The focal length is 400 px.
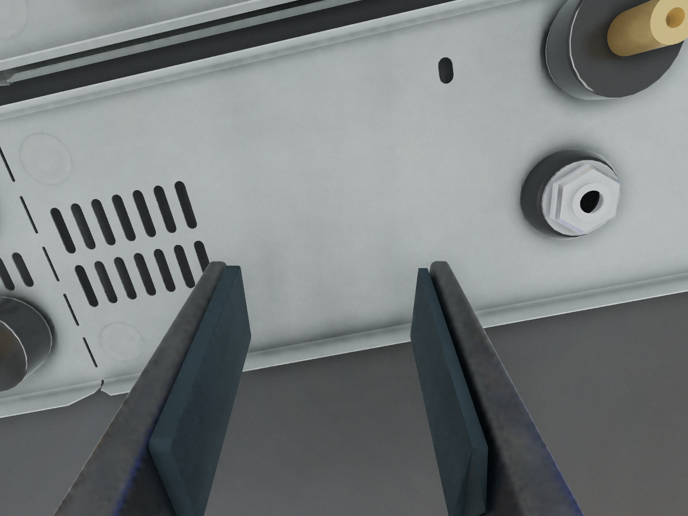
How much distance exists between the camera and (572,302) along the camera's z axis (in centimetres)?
14.5

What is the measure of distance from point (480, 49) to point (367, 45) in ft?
0.113

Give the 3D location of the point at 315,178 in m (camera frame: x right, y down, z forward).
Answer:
(-0.010, -0.027, 0.134)

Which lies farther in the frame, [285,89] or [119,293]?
[119,293]

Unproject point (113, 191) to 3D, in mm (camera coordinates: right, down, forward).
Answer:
(-78, -23, 135)

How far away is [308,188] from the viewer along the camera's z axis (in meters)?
0.135

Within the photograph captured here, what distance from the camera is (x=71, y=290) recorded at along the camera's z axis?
146 mm

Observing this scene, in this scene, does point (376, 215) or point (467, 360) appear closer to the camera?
point (467, 360)

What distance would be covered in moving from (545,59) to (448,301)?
0.094 metres

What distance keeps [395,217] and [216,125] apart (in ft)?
0.217

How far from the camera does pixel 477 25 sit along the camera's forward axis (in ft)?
0.396

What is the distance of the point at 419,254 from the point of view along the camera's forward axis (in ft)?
0.468

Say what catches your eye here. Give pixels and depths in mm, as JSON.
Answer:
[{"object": "black collar", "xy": [567, 180], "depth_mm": 121}, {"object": "black cylinder", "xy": [619, 32], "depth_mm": 102}]

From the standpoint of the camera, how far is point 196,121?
0.420 ft

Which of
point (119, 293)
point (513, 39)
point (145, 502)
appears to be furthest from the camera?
point (119, 293)

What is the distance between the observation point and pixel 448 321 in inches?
2.91

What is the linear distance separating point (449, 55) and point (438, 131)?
0.073 feet

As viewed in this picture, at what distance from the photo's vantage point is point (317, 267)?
14.4 cm
